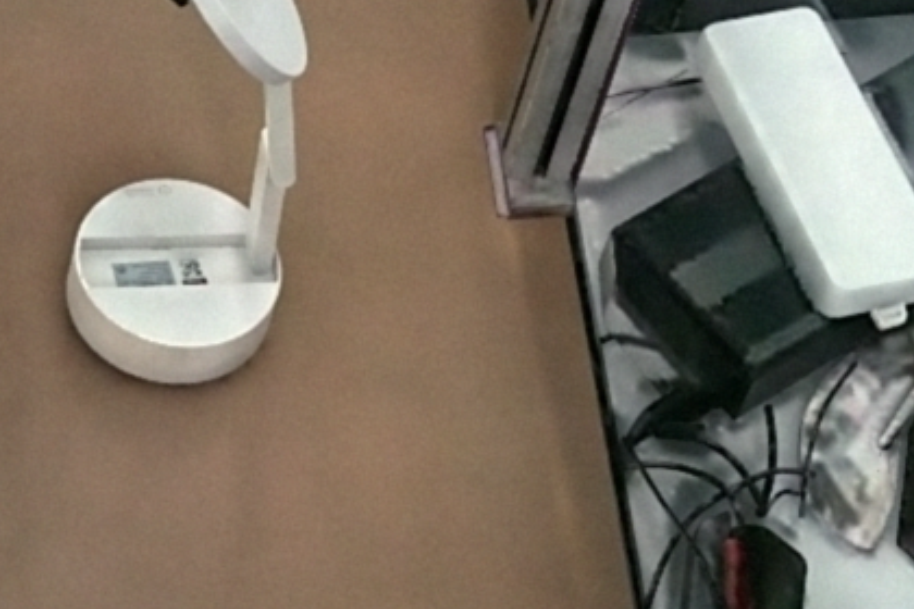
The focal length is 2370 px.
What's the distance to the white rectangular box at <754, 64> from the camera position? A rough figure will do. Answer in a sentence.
From the lens, the white rectangular box at <754, 64> is about 1.4 meters away.
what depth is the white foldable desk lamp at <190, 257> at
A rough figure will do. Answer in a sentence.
The camera's distance to the white foldable desk lamp at <190, 257> comes out to 1.3 meters.
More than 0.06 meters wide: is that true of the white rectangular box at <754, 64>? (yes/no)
Yes
